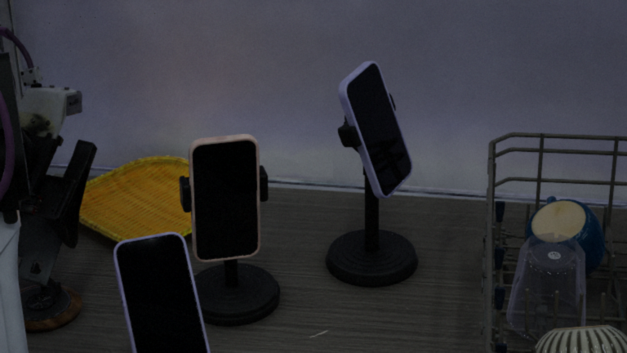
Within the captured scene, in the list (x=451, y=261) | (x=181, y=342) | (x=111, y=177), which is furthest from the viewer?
(x=111, y=177)

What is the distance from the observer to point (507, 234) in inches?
61.56

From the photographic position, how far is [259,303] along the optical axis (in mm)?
1475

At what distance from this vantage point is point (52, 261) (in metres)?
1.447

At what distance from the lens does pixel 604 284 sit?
152.9cm

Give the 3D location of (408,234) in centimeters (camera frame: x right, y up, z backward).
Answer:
(12.2, -7.4, -163.8)

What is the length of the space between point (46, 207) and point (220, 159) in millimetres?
199

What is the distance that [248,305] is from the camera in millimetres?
1471

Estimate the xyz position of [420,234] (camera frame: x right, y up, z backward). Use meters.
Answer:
(0.137, -0.075, -1.636)

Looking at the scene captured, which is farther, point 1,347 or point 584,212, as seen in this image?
point 584,212

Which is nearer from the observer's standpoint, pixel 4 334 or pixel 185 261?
pixel 4 334

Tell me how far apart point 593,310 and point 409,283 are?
0.715 feet

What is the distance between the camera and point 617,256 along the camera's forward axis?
158.4cm

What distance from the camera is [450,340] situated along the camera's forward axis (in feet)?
4.712

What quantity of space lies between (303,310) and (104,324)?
230mm

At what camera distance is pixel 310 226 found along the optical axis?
165.9 centimetres

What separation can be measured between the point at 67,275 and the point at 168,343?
327 millimetres
